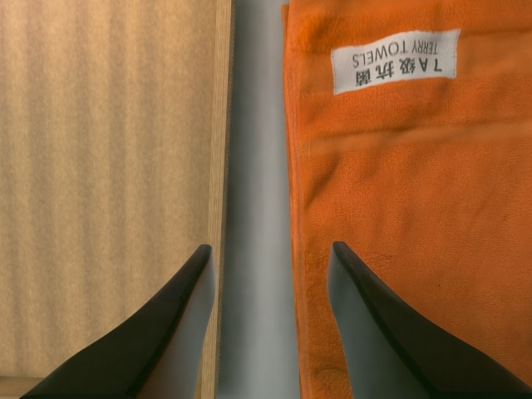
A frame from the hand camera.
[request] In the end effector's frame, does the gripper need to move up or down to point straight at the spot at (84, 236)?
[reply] down
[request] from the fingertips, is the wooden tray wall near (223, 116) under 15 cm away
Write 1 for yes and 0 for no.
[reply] 1
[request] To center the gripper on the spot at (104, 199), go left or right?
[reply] left
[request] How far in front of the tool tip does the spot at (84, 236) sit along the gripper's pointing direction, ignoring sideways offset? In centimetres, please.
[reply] 5.8
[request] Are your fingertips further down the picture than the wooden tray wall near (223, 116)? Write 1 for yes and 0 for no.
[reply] 1
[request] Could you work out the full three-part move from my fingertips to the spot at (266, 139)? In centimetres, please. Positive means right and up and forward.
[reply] (-0.2, 2.5, 9.2)
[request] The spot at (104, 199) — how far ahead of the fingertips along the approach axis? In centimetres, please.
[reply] 6.7
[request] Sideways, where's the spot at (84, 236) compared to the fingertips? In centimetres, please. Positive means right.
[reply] -12.2
